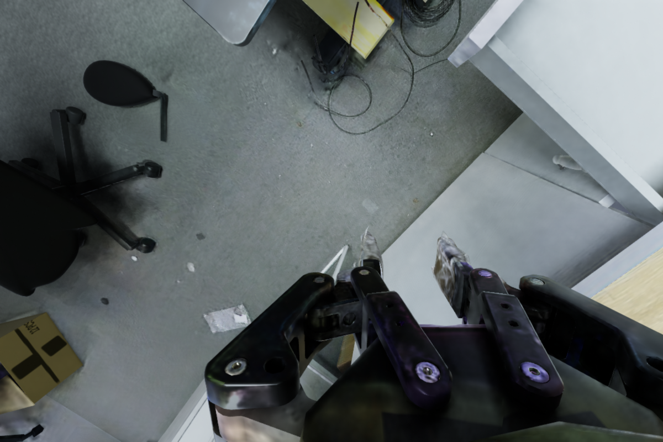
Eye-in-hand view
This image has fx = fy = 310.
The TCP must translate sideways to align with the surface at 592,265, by 10.7 in to the right.
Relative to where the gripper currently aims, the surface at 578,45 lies 9.7 in to the right and 6.2 in up.
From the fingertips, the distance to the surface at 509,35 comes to 14.0 in.
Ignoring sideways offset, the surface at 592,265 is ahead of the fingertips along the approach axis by 7.1 in.
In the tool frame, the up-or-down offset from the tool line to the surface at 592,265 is 4.0 in down.
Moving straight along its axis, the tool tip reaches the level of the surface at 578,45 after 10.0 in.
